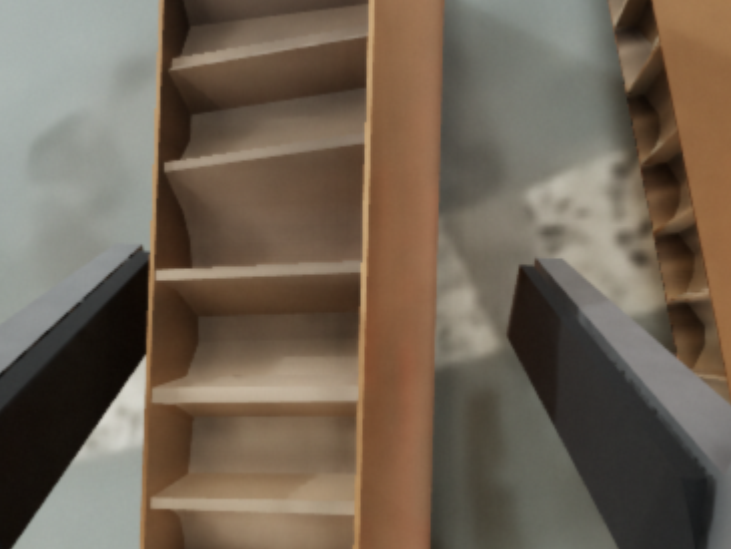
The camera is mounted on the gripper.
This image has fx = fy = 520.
The surface at x=303, y=455 lies at roughly 6 centimetres from the camera.
The distance between the lens and the surface at x=285, y=455 is 6 centimetres.
When the surface at x=557, y=141 and the surface at x=389, y=465 are compared by distance to the camera, the closer is the surface at x=389, y=465.
Between the surface at x=243, y=407 and the surface at x=723, y=129, the one lying at greater depth is the surface at x=723, y=129.
The camera is separated from the surface at x=719, y=41 by 11 centimetres.
